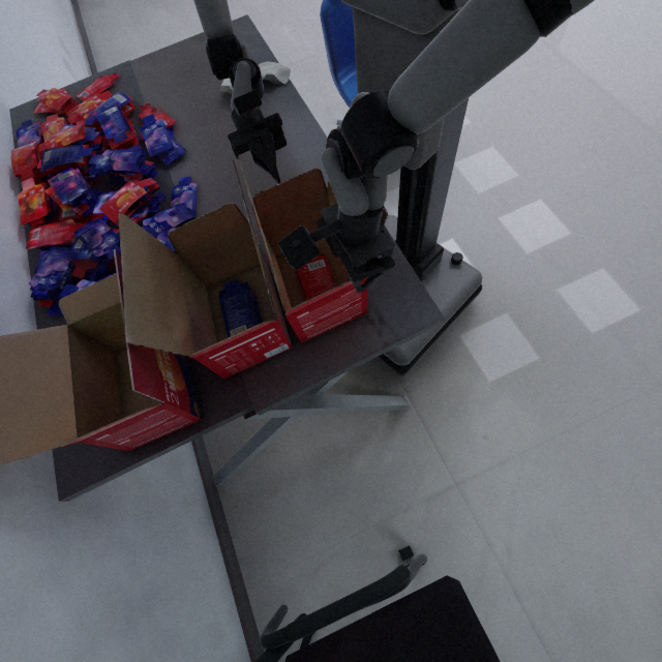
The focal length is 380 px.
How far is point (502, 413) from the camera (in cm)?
138.9
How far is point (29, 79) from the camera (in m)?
1.430
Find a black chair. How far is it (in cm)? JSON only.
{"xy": [412, 625], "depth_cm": 83.2}
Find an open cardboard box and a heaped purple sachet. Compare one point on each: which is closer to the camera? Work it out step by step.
Open cardboard box: pixel (217, 254), depth ≈ 76.7 cm
Heaped purple sachet: pixel (69, 182), depth ≈ 92.2 cm
Depths: 76.7 < 92.2
Answer: open cardboard box
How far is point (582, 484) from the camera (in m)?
1.272
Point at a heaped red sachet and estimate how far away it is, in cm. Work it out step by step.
Location: (103, 82)
Opposite edges: (80, 98), (117, 73)
Span in pixels = √((117 − 80)² + (98 − 73)²) = 45 px
Real span ≈ 13.6 cm
Distance from the camera = focal length × real span / span in pixels = 380 × 13.6 / 45 = 114.8 cm
